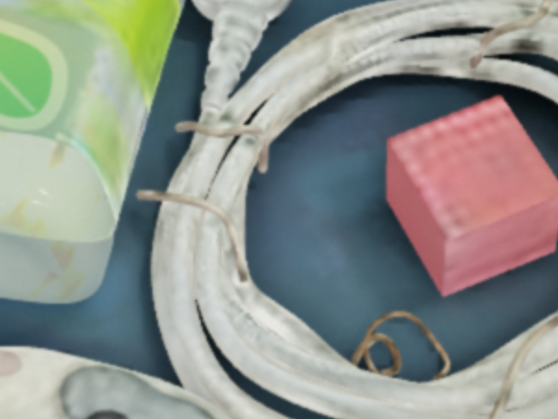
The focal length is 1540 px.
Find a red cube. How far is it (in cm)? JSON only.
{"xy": [493, 194], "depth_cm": 41.9}
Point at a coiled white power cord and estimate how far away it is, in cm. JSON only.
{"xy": [553, 399], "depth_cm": 39.7}
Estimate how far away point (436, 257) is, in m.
0.428
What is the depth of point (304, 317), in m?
0.438
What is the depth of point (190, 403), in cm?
40.0
